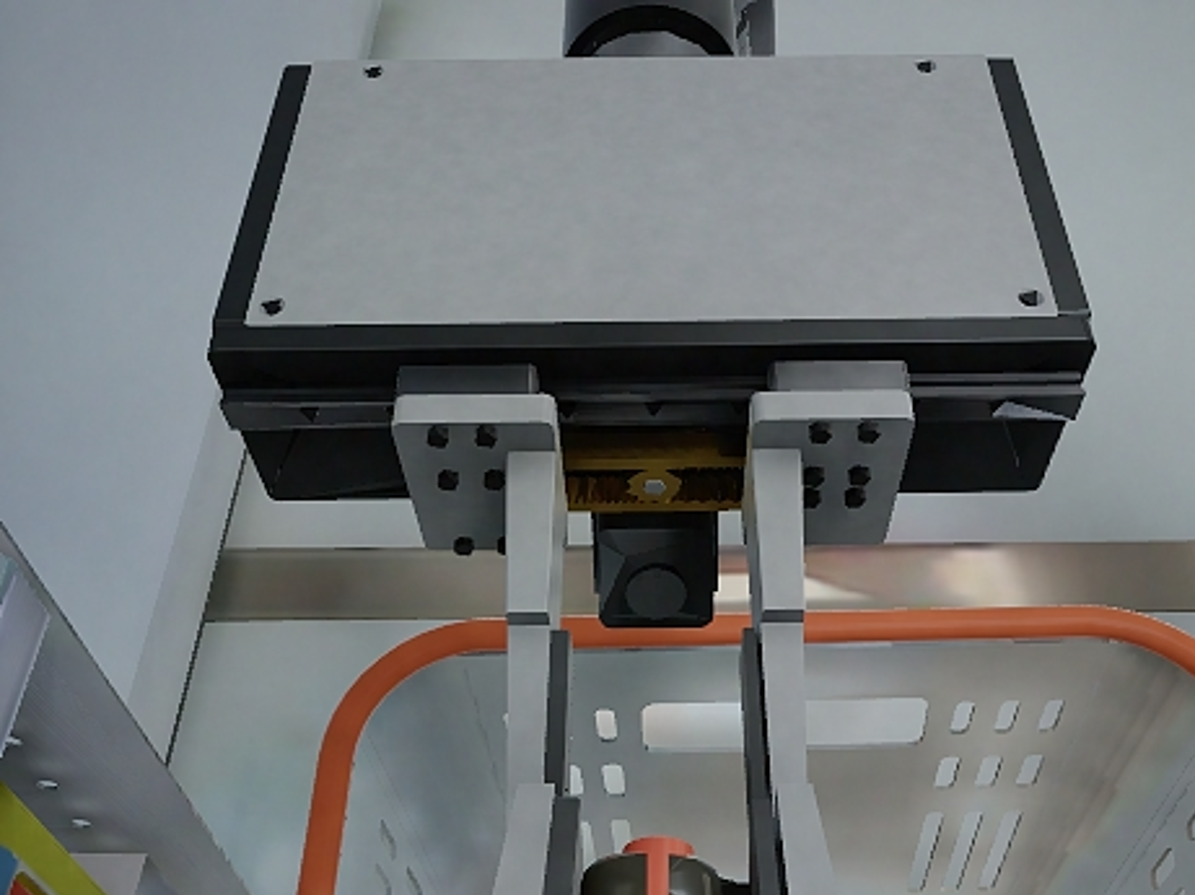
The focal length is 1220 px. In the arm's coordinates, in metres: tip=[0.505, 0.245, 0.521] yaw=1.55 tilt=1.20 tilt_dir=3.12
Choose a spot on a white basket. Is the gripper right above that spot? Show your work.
White basket: pixel (1121, 756)
Spot straight below the gripper: below the picture
Error right in the picture: about 0.185 m
Error up in the picture: about 0.170 m
Picture right, in the arm's axes = (cos(yaw), sin(yaw)) = (cos(1.55), sin(1.55)) = (0.021, 1.000)
Picture up, in the arm's axes = (-sin(yaw), cos(yaw)) = (-1.000, 0.021)
Move = error right * picture right + error up * picture up = 0.185 * (0.021, 1.000) + 0.170 * (-1.000, 0.021) = (-0.166, 0.189) m
Goal = tip + move = (0.505, 0.245) + (-0.166, 0.189) = (0.339, 0.434) m
Length of the move = sqrt((-0.166)^2 + 0.189^2) = 0.252 m
Lined up (within 0.02 m)? 0.252 >= 0.02, so no
